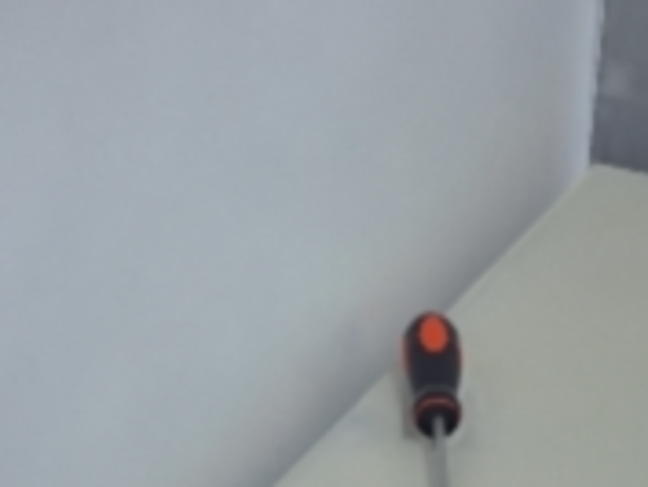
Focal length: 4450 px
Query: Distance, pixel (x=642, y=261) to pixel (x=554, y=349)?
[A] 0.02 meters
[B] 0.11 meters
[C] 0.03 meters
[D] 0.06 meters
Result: [B] 0.11 meters
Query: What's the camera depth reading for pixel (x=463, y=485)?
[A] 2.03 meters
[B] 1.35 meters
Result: [A] 2.03 meters
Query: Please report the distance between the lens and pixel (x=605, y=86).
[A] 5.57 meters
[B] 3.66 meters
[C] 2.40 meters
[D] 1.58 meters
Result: [C] 2.40 meters
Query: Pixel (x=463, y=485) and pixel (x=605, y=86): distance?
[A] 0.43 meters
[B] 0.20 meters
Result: [A] 0.43 meters
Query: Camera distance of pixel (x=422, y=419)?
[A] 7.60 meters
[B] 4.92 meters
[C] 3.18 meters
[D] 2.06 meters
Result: [D] 2.06 meters
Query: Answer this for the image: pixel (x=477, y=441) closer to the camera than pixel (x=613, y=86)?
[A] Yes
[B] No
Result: [A] Yes
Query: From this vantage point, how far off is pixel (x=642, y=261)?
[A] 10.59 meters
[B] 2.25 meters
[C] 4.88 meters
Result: [B] 2.25 meters
